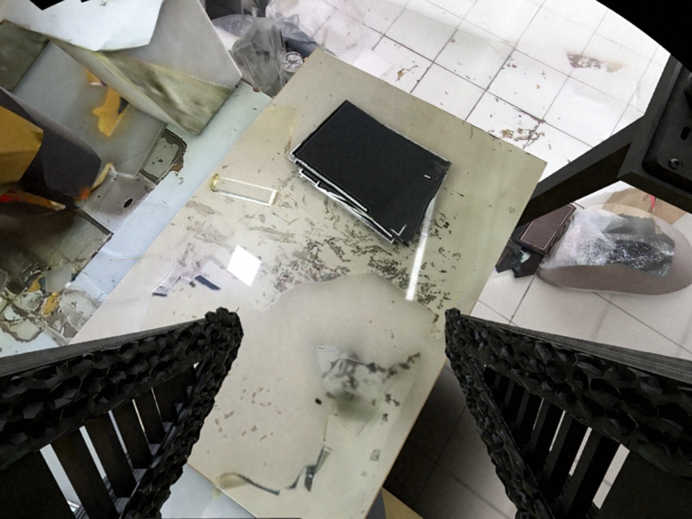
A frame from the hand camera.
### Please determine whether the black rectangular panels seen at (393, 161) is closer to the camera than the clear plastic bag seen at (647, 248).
Yes

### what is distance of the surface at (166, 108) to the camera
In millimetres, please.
196 mm

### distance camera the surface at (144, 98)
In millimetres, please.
192 mm

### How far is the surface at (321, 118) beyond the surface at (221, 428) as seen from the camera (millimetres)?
51 mm

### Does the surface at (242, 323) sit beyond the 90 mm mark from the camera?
Yes

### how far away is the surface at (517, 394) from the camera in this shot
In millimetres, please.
62 mm

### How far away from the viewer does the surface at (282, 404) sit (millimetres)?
170 mm

